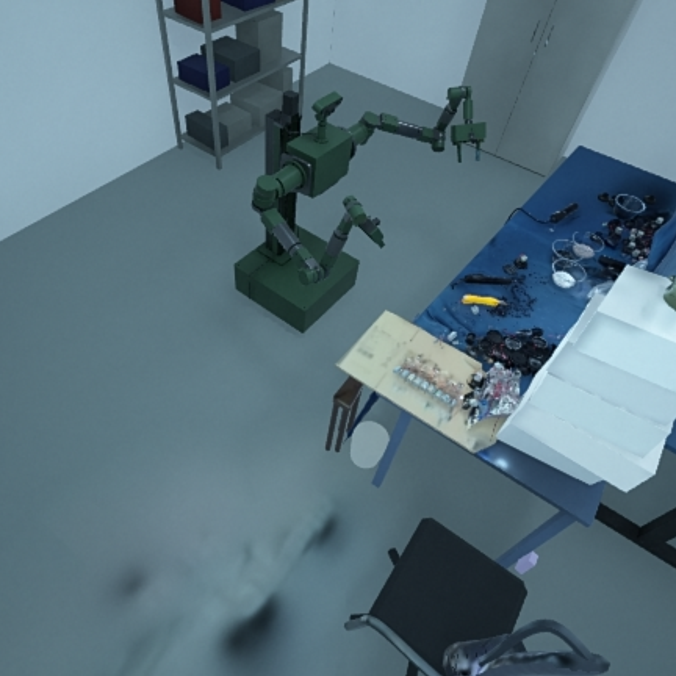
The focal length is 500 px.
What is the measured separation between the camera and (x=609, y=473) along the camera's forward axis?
1.462 meters

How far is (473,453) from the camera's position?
1.628 metres

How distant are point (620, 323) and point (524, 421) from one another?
474 mm

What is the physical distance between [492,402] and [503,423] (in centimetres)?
7.8

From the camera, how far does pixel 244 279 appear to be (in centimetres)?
274.4

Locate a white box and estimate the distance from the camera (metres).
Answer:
[587, 417], 1.394 metres

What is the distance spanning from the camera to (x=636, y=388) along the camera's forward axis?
4.184 feet

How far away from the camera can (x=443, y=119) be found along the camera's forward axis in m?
2.393

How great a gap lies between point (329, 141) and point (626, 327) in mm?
1464

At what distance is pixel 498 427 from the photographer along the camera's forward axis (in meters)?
1.690

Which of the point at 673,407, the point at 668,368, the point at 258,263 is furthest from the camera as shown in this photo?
the point at 258,263

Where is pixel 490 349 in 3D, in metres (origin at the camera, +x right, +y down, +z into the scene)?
(0.559, 0.042, 1.851)

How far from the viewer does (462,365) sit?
1835 millimetres

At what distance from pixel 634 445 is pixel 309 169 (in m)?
1.515

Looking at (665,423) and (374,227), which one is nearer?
(665,423)

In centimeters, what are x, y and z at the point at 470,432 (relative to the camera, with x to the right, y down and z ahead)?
(43.5, 31.1, 166.6)

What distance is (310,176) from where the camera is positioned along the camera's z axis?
6.866 ft

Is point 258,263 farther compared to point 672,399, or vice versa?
point 258,263

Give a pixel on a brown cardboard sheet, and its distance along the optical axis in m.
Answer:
(371, 363), 1.793 m
